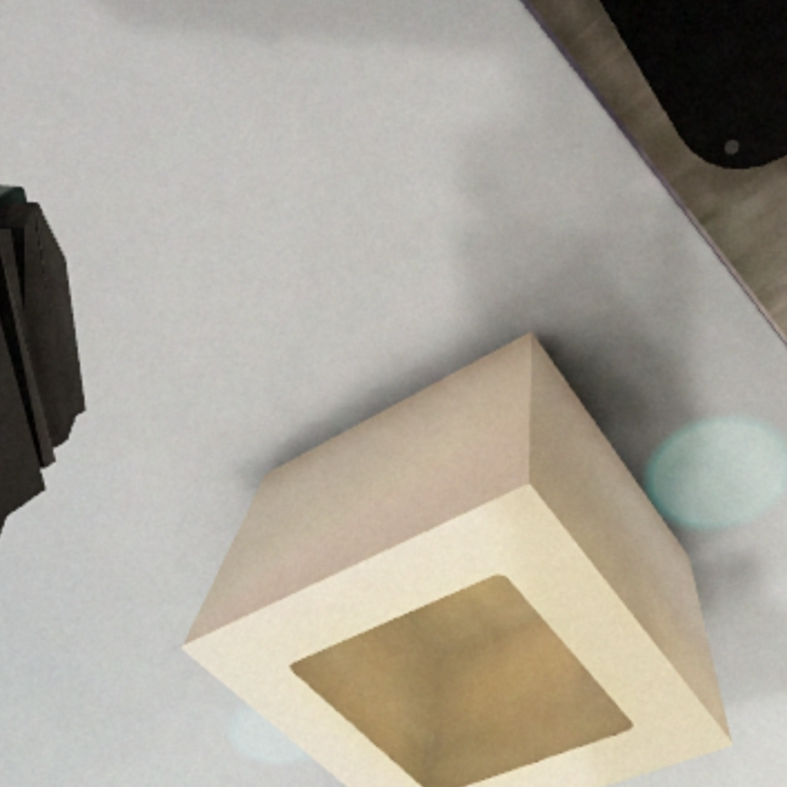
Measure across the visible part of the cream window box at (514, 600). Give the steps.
Actual size ~ 14.7 cm
Endpoints: (278, 728), (664, 520)
Size in pixels = sqrt((664 - 278)**2 + (728 - 520)**2) = 438 px
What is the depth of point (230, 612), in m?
0.23
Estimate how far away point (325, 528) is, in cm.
23.4
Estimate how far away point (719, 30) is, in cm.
61.6
